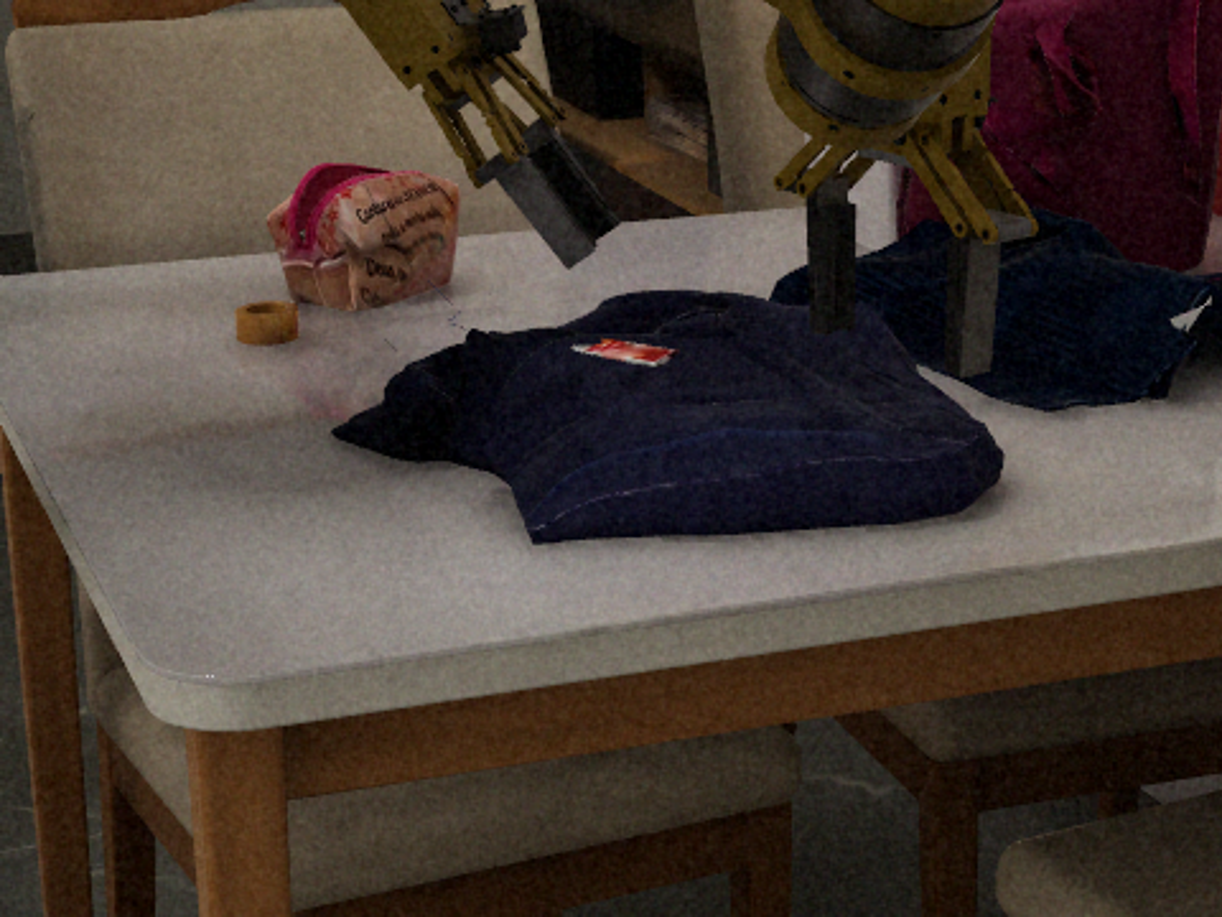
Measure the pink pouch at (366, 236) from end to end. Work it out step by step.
Actual span ≈ 13.5 cm
Opposite edges: (273, 236), (457, 236)
Span in pixels = 457 - 273 = 184 px
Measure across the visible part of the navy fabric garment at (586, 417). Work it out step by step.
Actual span ≈ 37.8 cm
Opposite edges: (331, 430), (951, 399)
Span in pixels = √((951 - 331)² + (430 - 399)²) = 621 px
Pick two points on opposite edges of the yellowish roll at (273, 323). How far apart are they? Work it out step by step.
Actual span ≈ 4.4 cm
Opposite edges: (234, 323), (299, 323)
Span in pixels = 299 - 234 = 65 px
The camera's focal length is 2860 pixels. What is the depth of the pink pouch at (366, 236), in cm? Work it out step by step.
Depth = focal length · actual span / span in pixels = 2860 · 13.5 / 184 = 209.8 cm
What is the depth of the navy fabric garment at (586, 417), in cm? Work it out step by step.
Depth = focal length · actual span / span in pixels = 2860 · 37.8 / 621 = 174.1 cm
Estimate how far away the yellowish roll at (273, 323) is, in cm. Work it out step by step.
Depth = focal length · actual span / span in pixels = 2860 · 4.4 / 65 = 193.6 cm
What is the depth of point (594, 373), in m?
1.70
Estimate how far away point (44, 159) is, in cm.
220.8
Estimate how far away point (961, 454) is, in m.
1.60
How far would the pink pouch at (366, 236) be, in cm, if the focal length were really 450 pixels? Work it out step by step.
Depth = focal length · actual span / span in pixels = 450 · 13.5 / 184 = 33.0 cm
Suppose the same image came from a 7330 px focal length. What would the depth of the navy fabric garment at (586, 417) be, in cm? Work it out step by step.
Depth = focal length · actual span / span in pixels = 7330 · 37.8 / 621 = 446.2 cm
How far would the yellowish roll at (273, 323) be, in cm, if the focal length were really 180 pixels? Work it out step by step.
Depth = focal length · actual span / span in pixels = 180 · 4.4 / 65 = 12.2 cm
